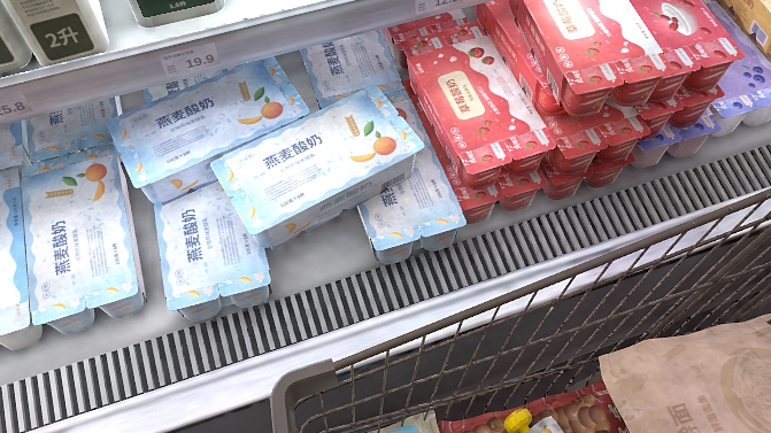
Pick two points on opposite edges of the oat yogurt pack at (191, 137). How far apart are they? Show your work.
Actual span ≈ 24.3 cm
Endpoints: (125, 167), (297, 90)
Apparent span = √((297 - 125)² + (167 - 90)²) = 188 px
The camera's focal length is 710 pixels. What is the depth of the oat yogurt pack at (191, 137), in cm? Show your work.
Distance from the camera = focal length · actual span / apparent span = 710 · 24.3 / 188 = 91.8 cm
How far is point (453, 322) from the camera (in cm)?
63.3
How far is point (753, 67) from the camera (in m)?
1.071
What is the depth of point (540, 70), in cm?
91.4
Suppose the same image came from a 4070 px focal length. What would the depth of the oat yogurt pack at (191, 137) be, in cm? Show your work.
Distance from the camera = focal length · actual span / apparent span = 4070 · 24.3 / 188 = 526.1 cm
